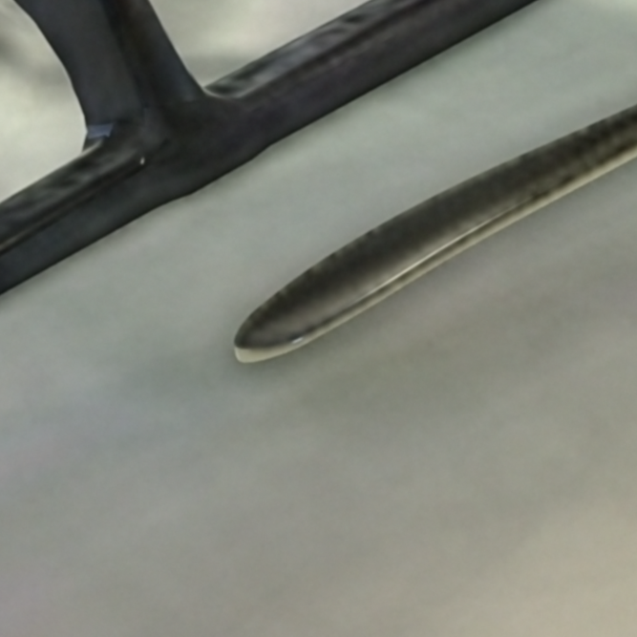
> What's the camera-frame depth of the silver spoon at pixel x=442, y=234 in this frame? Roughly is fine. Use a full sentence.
The distance from the camera to the silver spoon at pixel x=442, y=234 is 0.43 m.
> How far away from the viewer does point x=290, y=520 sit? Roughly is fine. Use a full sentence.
Point x=290, y=520 sits 0.40 m from the camera.
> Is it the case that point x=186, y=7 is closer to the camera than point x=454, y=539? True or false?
false
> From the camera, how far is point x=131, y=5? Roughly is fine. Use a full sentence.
Seen from the camera, point x=131, y=5 lies at a depth of 0.47 m.
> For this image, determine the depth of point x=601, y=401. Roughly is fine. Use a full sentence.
The range from the camera to point x=601, y=401 is 0.41 m.
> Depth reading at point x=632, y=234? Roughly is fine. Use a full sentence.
The camera is separated from point x=632, y=234 by 0.45 m.
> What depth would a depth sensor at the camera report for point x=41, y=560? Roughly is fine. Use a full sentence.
From the lens, point x=41, y=560 is about 0.40 m away.
